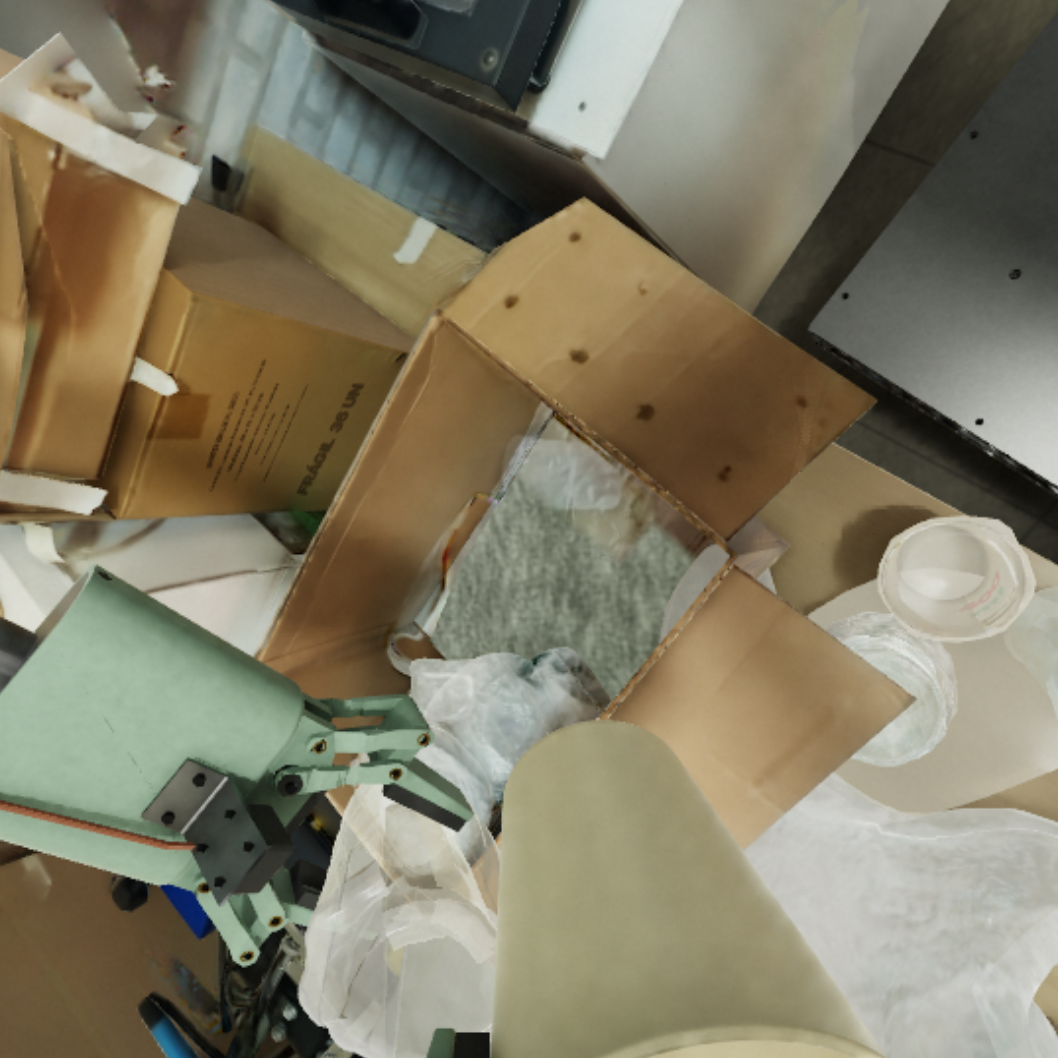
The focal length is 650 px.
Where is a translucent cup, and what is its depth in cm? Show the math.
Position in the image: (939, 598)
Opposite edges: (935, 519), (975, 639)
Apparent size = sqrt((975 - 935)^2 + (639 - 519)^2) = 126 px
Actual size ≈ 8.5 cm
Depth = focal length * actual size / apparent size = 650 * 8.5 / 126 = 43.8 cm
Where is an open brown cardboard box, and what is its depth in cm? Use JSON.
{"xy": [750, 415], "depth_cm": 39.5}
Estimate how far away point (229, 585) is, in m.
0.63
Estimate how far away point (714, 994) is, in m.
0.11
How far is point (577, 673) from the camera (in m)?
0.66
